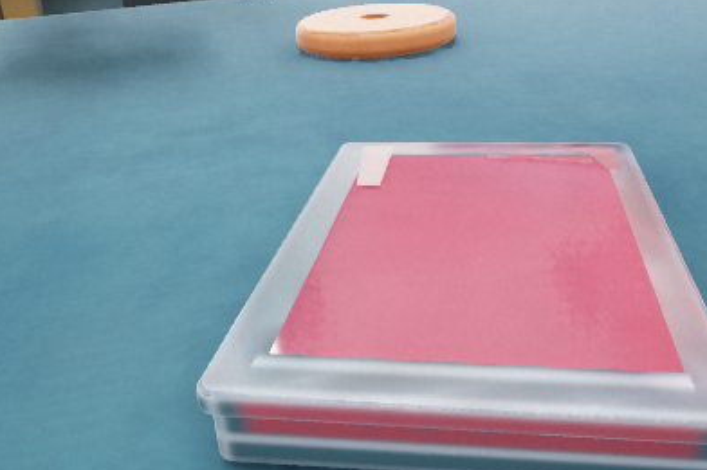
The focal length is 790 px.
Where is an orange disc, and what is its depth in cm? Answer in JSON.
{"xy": [421, 27], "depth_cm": 39.8}
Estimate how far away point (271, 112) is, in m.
0.324
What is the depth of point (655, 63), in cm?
35.4
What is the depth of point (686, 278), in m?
0.152
